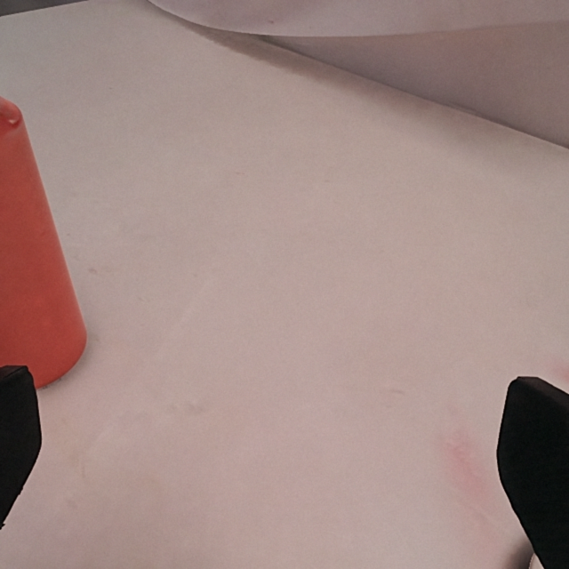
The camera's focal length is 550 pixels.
Input: Determine whether point x=61, y=192 is located at a distance greater than 20 cm from the camera. Format: JSON
Output: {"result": true}
Input: Find the real distance, not the image one, between point x=554, y=150 and point x=530, y=173. [cm] Format: JSON
Output: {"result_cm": 6.4}
Input: What distance separates point x=348, y=460 from the camera in cm? Format: JSON
Output: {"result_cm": 28.7}
Input: Are the camera and point x=530, y=173 separated by more than 40 cm? Format: JSON
Output: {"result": true}
Input: i need the depth for point x=268, y=423
[cm] Format: JSON
Output: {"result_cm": 30.4}
Input: So how far away from us is point x=520, y=405 in this picture in cm? Format: JSON
Output: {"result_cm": 11.0}
Input: Point x=100, y=539: less than 40 cm from camera? Format: JSON
Output: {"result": true}
